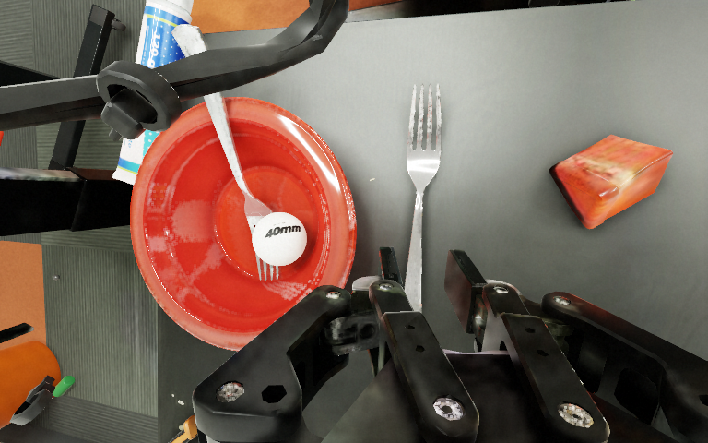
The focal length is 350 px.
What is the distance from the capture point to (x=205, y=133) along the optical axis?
0.824ft

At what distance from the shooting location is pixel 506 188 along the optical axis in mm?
249

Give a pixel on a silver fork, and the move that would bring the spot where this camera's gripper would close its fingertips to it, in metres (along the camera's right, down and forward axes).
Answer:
(262,209), offset (-0.103, -0.031, 0.104)

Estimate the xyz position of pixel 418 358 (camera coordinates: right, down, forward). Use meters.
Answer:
(0.015, 0.033, 0.084)

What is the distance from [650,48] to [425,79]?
0.139 m

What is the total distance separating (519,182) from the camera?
0.810 ft

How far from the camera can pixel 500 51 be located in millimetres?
244

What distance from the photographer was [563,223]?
0.792ft

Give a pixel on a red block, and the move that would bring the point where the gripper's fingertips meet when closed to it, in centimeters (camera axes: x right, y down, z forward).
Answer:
[583, 185], offset (10.3, -4.3, 3.6)

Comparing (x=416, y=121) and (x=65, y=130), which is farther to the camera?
(x=65, y=130)

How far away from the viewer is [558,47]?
0.235m

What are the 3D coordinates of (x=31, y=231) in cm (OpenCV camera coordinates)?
(-40.5, 1.2, 44.4)

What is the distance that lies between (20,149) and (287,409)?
6.172ft

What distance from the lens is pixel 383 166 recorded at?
27.1 cm

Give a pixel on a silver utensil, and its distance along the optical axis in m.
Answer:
(418,166), 0.262 m

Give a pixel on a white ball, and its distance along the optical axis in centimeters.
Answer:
[275, 241], 24.5 centimeters

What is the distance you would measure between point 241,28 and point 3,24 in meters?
1.060

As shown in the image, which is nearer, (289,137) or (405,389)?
(405,389)

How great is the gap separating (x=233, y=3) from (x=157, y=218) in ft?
3.572

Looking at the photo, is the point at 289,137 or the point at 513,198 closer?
the point at 289,137

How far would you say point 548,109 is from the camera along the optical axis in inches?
9.41
